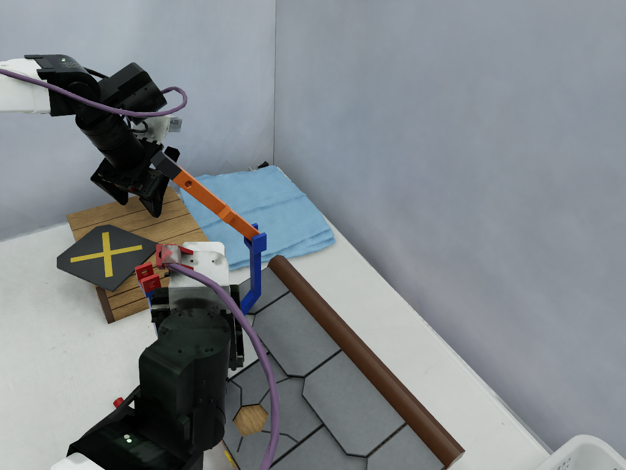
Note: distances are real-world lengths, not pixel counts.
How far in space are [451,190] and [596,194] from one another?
23.4 cm

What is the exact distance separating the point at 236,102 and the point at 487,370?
0.80 meters

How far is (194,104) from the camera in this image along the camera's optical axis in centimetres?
108.5

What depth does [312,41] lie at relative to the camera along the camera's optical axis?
97.5cm

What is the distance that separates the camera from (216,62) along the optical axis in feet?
3.46

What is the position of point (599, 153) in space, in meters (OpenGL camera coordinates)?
(0.332, 0.094, -0.549)

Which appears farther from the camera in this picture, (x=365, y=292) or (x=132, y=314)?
(x=365, y=292)

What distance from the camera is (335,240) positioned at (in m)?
1.02

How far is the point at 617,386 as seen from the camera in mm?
627

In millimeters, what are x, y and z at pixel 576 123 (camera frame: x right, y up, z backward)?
(312, 131, -561)

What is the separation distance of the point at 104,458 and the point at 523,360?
25.24 inches

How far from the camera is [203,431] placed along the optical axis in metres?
0.40

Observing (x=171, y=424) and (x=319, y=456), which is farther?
(x=319, y=456)

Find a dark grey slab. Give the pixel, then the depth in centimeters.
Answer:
(114,251), 80.8 centimeters

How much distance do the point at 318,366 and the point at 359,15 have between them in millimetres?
597

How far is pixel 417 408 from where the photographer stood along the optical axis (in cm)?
55.9

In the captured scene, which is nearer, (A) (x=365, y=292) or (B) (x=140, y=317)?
(B) (x=140, y=317)

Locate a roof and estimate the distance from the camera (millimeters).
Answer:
[281, 306], 686 millimeters

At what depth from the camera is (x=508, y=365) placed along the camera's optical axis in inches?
31.01
